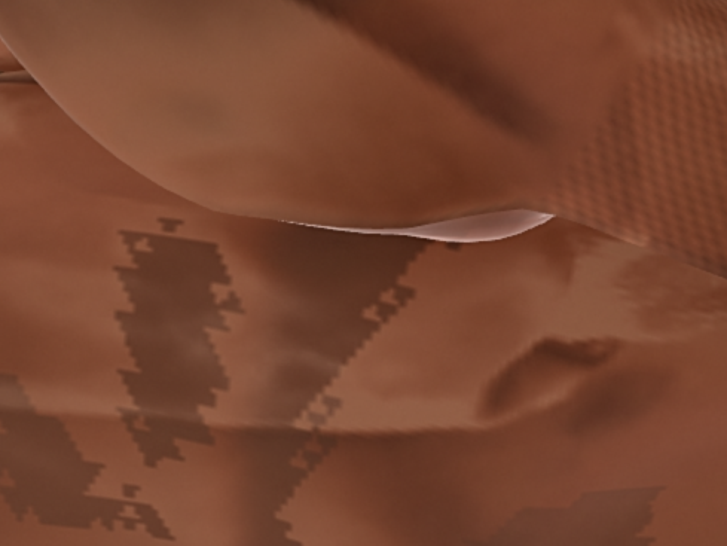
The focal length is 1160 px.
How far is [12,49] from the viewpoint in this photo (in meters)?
0.22

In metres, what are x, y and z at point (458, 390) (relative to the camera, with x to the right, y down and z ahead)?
(0.022, 0.027, 0.265)

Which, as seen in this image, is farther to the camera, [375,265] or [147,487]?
[147,487]

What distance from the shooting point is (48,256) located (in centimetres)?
28.0

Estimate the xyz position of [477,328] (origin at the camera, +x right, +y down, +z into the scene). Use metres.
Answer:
(0.026, 0.012, 0.263)

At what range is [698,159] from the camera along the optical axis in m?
0.23

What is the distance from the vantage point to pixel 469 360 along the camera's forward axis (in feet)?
0.87

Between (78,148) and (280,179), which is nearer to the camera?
(280,179)

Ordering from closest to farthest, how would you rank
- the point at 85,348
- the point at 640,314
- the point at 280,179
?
the point at 280,179 → the point at 640,314 → the point at 85,348

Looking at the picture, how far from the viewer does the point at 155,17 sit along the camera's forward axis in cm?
21.5

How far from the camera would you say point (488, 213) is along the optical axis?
0.707ft

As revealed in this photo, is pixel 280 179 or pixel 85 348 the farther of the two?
pixel 85 348

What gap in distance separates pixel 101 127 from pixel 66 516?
0.13m

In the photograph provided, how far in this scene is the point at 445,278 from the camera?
0.870 ft

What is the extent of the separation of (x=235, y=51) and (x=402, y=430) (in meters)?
0.10

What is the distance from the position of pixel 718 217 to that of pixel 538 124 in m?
0.04

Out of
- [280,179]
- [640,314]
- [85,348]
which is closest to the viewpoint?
[280,179]

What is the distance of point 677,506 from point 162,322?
0.439ft

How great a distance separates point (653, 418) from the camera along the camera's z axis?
26.4 centimetres

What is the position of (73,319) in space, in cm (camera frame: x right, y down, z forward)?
(-7.2, 1.1, 28.3)

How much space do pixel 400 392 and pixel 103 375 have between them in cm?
7.5

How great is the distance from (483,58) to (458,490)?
0.11m

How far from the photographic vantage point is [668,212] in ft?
0.74
